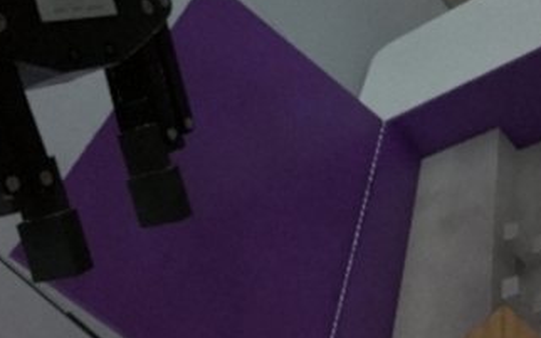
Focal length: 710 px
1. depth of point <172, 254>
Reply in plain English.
12 inches.
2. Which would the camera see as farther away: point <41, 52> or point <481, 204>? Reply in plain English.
Point <481, 204> lies farther out.
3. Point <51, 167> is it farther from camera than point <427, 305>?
no
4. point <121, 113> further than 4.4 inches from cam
yes
